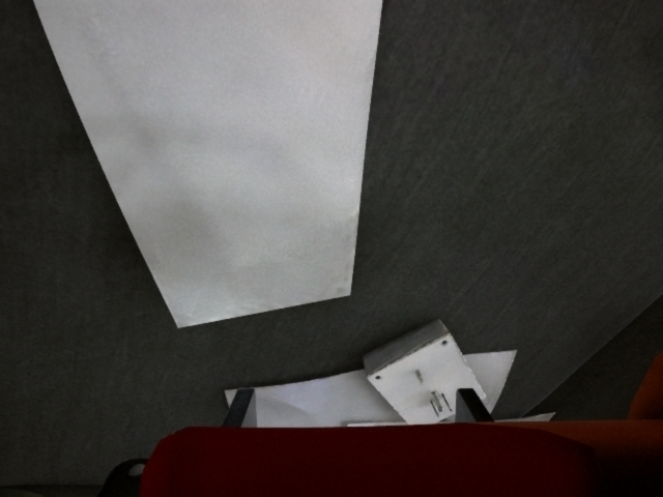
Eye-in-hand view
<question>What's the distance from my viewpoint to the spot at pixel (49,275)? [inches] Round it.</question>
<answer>Roughly 10 inches.</answer>
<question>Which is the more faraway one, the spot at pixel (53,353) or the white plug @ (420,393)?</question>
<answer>The white plug @ (420,393) is the more distant one.</answer>
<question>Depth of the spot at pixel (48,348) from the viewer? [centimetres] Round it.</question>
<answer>I'd estimate 29 centimetres.</answer>
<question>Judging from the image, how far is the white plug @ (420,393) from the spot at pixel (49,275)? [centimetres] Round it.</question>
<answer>31 centimetres or so.</answer>
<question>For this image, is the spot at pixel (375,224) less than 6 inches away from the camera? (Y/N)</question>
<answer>N.</answer>
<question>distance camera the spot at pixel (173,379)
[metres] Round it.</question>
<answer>The camera is 0.33 metres from the spot at pixel (173,379).</answer>
